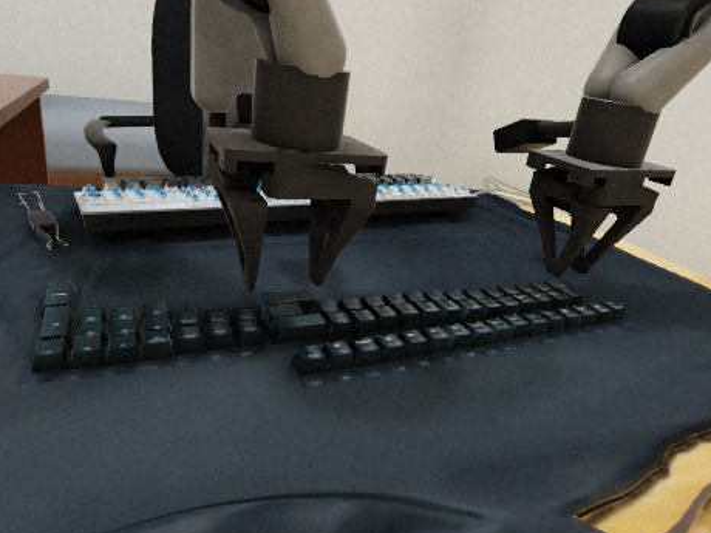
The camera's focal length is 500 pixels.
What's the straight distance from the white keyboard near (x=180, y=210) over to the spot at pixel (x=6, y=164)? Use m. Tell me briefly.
Best guess: 1.063m.

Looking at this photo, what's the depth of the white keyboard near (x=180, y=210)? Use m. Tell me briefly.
Looks like 0.434m.

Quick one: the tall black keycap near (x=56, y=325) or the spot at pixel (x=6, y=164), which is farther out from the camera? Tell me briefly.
Probably the spot at pixel (x=6, y=164).

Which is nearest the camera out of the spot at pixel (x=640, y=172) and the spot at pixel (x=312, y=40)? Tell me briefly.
That would be the spot at pixel (x=312, y=40).

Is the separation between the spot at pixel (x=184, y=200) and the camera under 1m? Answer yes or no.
yes

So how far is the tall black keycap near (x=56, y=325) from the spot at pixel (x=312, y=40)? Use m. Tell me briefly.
Somewhere around 0.216m.

